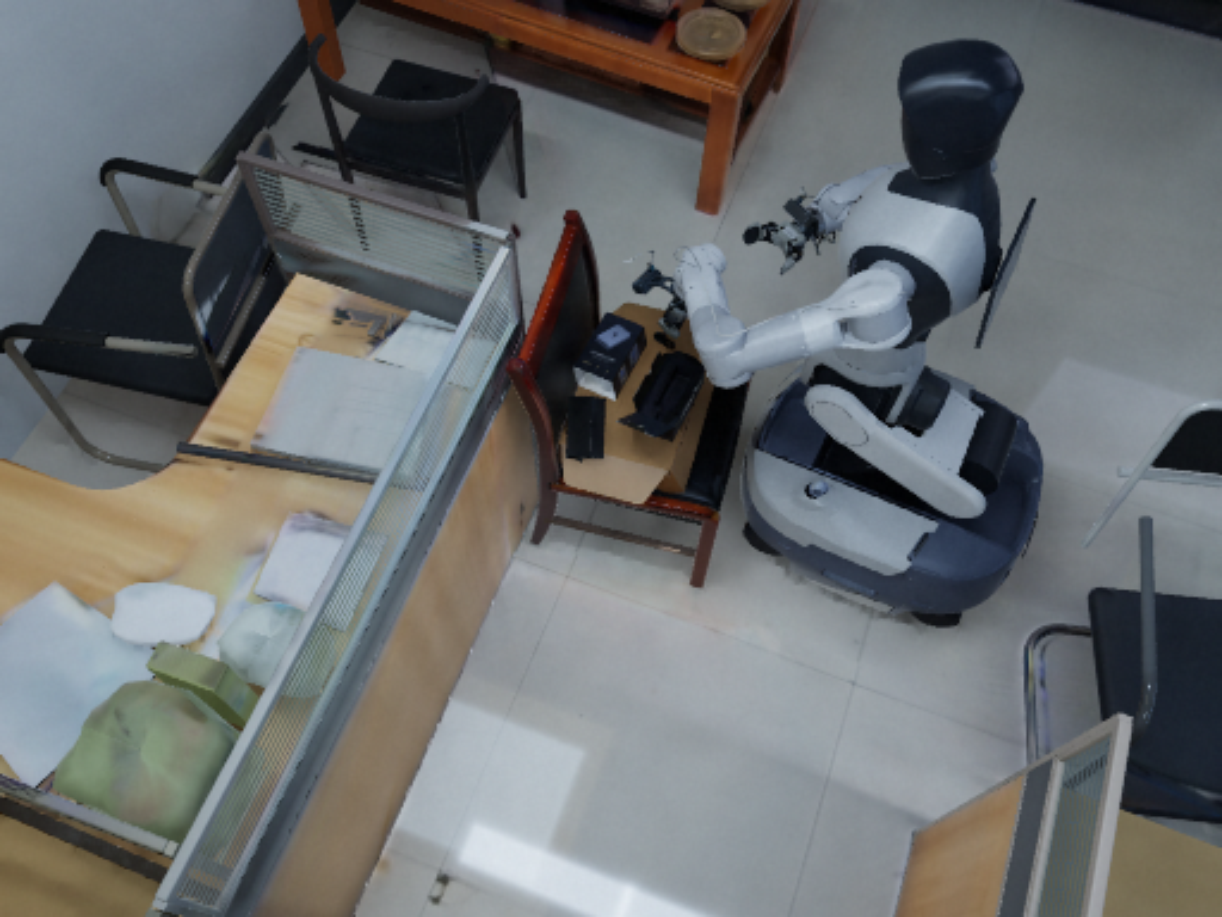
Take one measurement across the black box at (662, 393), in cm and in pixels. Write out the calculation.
True size: about 12.7 cm
Endpoints: (642, 382), (690, 408)
Apparent size = sqrt((690 - 642)^2 + (408 - 382)^2) = 55 px
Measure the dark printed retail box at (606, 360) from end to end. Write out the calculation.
True size: about 18.7 cm
Endpoints: (591, 388), (630, 320)
Apparent size = sqrt((630 - 591)^2 + (388 - 320)^2) = 78 px
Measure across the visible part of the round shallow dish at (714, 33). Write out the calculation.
True size: about 20.5 cm
Endpoints: (676, 33), (747, 33)
Apparent size = 747 - 676 = 71 px
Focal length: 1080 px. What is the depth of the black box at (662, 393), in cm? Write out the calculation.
Distance from the camera = focal length * true size / apparent size = 1080 * 12.7 / 55 = 249.4 cm
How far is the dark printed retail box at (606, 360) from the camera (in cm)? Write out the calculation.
Distance from the camera = focal length * true size / apparent size = 1080 * 18.7 / 78 = 258.9 cm
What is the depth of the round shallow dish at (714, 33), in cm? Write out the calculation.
Distance from the camera = focal length * true size / apparent size = 1080 * 20.5 / 71 = 311.8 cm
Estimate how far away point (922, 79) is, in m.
1.786
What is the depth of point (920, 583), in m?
2.598
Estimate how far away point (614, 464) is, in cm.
246.1
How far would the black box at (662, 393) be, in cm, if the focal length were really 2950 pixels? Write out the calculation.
Distance from the camera = focal length * true size / apparent size = 2950 * 12.7 / 55 = 681.2 cm
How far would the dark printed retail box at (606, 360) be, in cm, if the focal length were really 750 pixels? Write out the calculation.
Distance from the camera = focal length * true size / apparent size = 750 * 18.7 / 78 = 179.8 cm
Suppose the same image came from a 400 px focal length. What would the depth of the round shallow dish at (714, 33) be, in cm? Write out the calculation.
Distance from the camera = focal length * true size / apparent size = 400 * 20.5 / 71 = 115.5 cm
